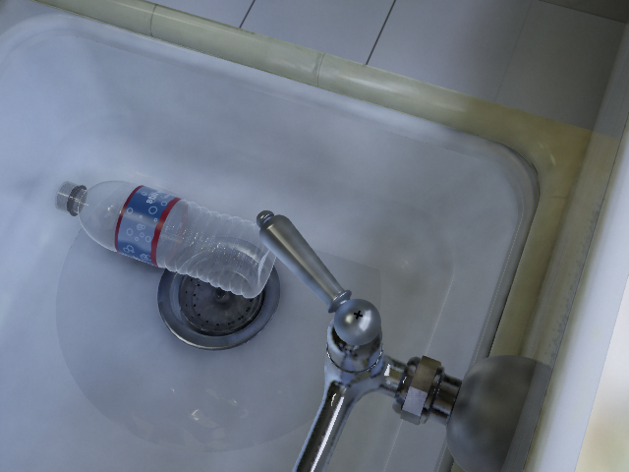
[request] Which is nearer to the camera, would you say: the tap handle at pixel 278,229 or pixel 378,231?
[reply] The tap handle at pixel 278,229
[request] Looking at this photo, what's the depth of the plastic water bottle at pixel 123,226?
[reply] 81.9 centimeters
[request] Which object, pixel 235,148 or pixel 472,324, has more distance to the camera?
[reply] Pixel 235,148
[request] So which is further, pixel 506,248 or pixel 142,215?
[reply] Pixel 142,215
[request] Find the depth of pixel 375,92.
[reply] 73.9 centimeters
